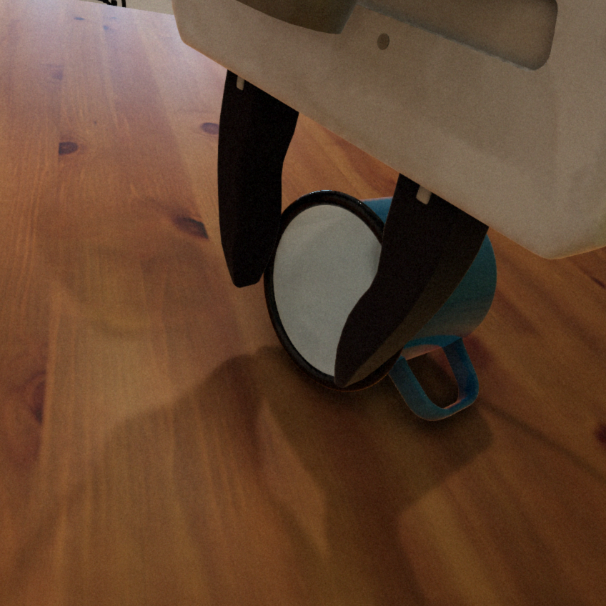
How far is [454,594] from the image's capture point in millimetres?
204

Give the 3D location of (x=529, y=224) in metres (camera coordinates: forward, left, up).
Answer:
(0.145, -0.056, 0.020)

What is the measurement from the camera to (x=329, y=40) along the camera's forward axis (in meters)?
0.182

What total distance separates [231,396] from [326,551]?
81 mm

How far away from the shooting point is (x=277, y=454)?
23.8 centimetres

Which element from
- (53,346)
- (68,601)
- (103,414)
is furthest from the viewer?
(53,346)

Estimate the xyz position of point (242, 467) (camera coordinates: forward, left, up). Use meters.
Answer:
(0.229, 0.024, -0.066)

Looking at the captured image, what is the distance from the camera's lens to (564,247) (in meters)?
0.142

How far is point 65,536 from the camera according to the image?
0.623ft

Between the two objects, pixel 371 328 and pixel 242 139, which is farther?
pixel 242 139

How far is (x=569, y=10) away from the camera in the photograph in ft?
0.417

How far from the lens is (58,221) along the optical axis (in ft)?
1.141

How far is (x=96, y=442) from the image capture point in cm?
22.3

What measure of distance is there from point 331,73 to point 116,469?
160 millimetres

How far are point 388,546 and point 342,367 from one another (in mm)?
68

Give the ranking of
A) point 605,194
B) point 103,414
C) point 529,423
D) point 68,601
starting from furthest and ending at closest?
point 529,423 → point 103,414 → point 68,601 → point 605,194

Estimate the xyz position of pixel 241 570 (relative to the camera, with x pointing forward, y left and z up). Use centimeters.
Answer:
(19.4, 2.1, -9.1)

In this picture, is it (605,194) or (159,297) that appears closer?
(605,194)

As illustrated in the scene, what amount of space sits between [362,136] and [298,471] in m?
0.133

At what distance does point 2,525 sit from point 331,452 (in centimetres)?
12.6

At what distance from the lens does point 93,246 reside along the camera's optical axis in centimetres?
33.4

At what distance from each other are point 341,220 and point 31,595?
0.685 feet

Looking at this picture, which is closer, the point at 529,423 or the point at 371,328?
the point at 371,328
